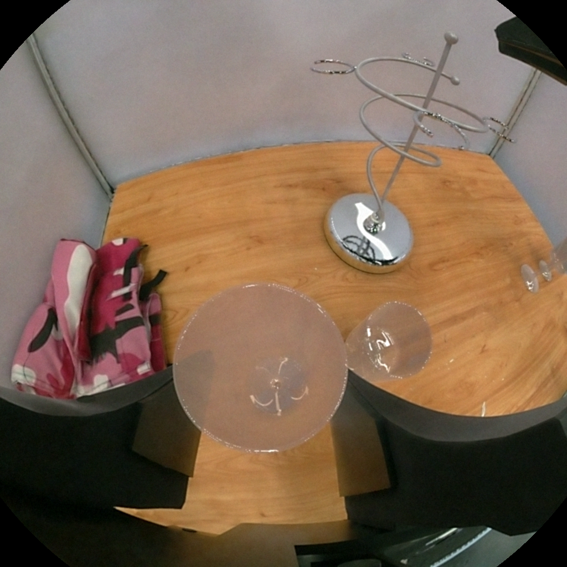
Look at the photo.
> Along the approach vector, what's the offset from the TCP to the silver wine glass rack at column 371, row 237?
23.7cm
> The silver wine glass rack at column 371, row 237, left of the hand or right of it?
Right
